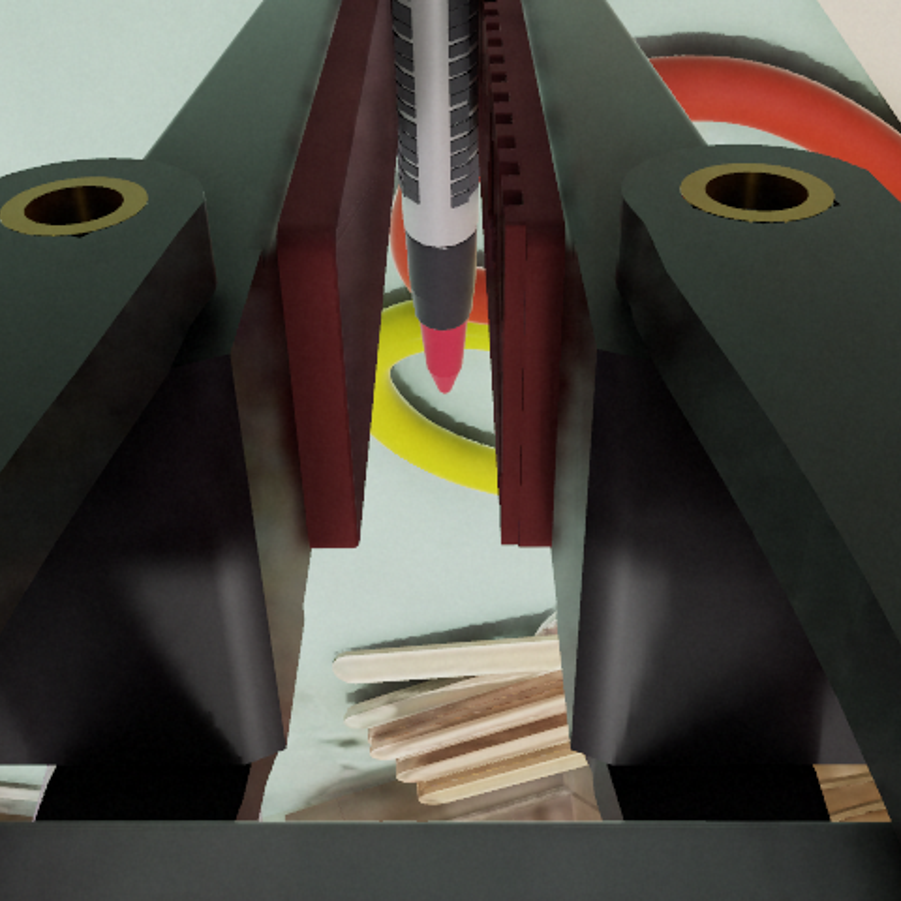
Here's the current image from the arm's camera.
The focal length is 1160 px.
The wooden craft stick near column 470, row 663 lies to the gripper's right.
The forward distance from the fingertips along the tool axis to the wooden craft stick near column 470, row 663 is 92 millimeters.
